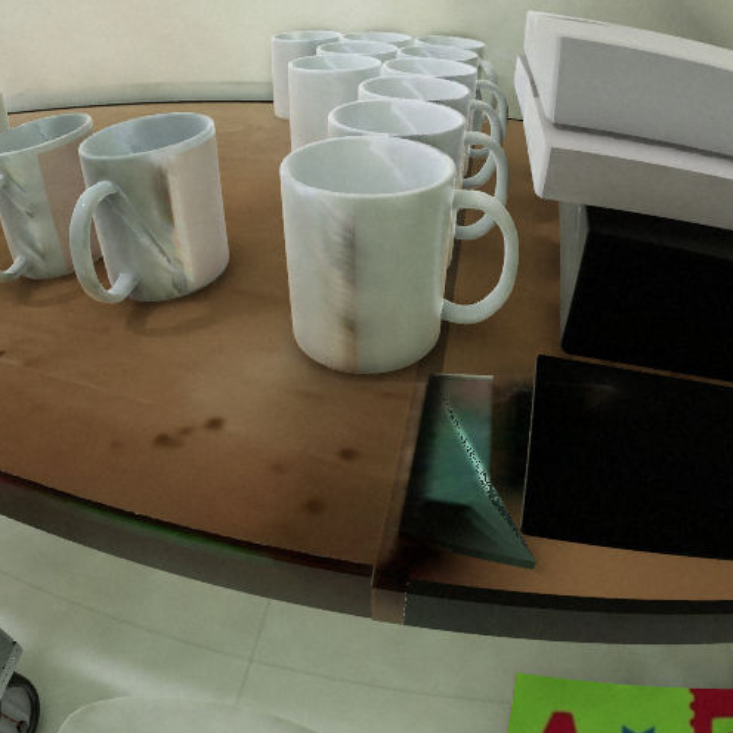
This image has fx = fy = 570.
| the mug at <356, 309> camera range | 26.3 centimeters |
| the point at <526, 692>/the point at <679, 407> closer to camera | the point at <679, 407> |
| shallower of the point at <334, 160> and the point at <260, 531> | the point at <260, 531> |
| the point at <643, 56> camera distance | 23.1 centimeters |
